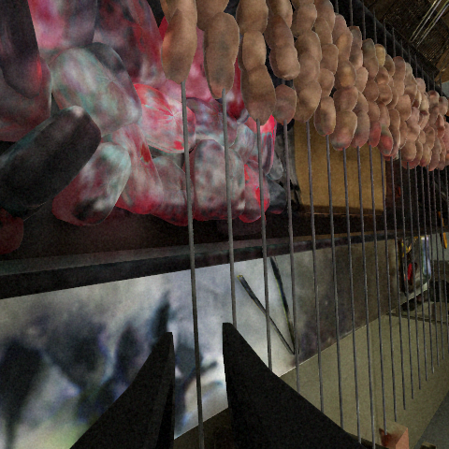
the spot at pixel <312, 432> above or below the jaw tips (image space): Below
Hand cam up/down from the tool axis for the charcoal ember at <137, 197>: Up
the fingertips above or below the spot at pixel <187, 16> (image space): Below
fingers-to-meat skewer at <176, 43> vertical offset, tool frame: Up 97 mm
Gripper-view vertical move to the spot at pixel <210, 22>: Up
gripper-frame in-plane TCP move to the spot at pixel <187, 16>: Left 3 mm; up 106 mm
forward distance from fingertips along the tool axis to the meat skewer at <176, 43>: 45 mm
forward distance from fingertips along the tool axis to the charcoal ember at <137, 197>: 95 mm
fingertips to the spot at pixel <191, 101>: 172 mm
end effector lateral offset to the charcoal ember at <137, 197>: Left 34 mm
